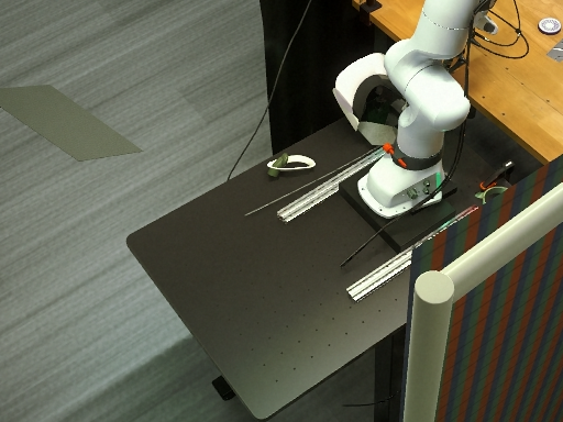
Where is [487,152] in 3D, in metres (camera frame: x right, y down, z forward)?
(0.800, -0.228, 3.447)

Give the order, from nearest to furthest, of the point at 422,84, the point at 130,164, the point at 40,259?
the point at 422,84
the point at 40,259
the point at 130,164

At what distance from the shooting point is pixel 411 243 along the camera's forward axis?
7.177 ft

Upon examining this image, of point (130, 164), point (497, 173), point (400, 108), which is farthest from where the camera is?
point (130, 164)

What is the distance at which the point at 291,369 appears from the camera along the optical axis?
2.043 m

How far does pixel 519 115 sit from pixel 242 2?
197.5 cm

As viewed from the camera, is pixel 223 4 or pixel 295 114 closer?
pixel 295 114

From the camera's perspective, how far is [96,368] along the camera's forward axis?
302.6cm

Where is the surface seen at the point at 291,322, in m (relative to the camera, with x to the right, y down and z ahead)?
(0.025, 0.266, 2.116)

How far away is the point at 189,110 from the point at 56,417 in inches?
54.63

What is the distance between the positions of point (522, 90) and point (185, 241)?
1.024 metres

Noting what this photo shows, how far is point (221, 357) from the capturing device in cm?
207.5

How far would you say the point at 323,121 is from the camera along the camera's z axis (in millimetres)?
3164

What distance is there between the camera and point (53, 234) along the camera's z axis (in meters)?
3.374

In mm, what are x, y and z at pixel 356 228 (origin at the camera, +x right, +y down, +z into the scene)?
(192, 43, 2262)

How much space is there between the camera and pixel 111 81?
3833 mm

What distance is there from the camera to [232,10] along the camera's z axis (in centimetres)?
404.3

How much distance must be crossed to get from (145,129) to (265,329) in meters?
1.744

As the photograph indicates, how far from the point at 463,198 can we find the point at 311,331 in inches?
21.41

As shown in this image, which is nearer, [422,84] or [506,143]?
[422,84]

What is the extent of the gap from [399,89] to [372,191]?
1.019 ft

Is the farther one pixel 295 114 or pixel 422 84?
pixel 295 114

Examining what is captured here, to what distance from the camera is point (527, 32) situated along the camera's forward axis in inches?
102.42
